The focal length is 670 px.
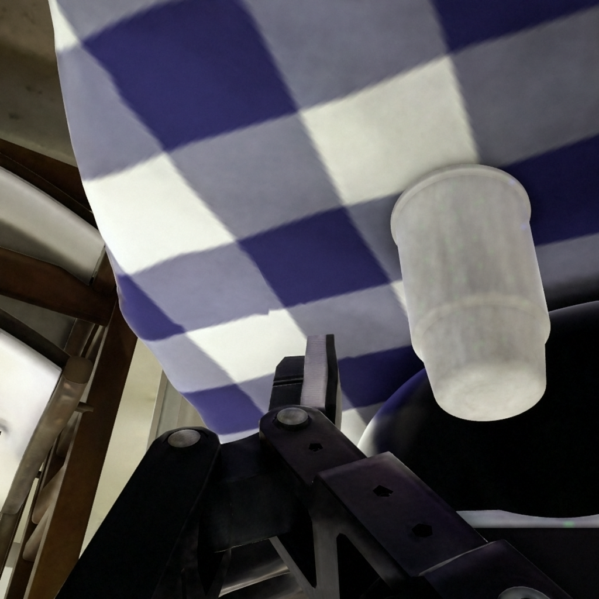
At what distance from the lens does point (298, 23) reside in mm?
173

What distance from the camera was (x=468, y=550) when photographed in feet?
0.258

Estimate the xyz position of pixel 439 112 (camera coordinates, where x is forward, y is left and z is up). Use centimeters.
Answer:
(19.2, -4.0, 5.4)

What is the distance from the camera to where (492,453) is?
21.1cm

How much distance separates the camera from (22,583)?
29.25 inches

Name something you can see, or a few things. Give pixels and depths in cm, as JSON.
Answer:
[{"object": "white container", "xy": [453, 275], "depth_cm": 18.2}]

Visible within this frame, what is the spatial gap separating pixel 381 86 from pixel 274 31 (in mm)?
34

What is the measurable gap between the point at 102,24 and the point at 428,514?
150mm

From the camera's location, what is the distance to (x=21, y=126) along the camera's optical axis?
1098 millimetres

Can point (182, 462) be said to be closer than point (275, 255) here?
Yes

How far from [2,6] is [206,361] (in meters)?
0.875

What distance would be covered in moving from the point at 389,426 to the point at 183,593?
16.7 cm

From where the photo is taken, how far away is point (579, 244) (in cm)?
23.0

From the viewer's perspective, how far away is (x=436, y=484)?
221 mm

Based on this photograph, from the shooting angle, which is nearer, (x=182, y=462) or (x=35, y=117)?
(x=182, y=462)

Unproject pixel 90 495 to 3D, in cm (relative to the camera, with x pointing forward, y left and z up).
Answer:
(59.0, 18.5, -17.3)

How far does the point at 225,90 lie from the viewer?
0.619ft

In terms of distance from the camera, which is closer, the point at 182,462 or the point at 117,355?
the point at 182,462
